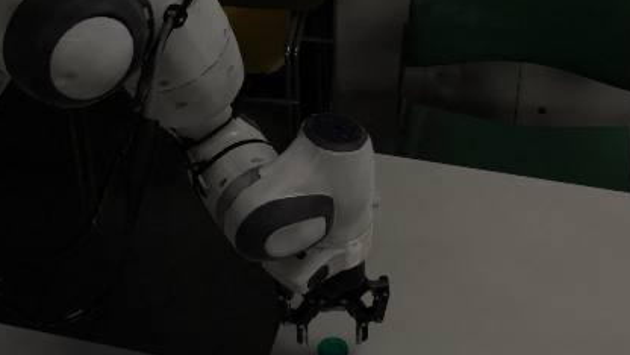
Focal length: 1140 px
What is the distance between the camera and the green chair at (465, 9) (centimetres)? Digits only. 217
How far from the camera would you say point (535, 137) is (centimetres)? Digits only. 222
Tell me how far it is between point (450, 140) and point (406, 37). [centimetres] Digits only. 22
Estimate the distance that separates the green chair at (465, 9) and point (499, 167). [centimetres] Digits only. 31
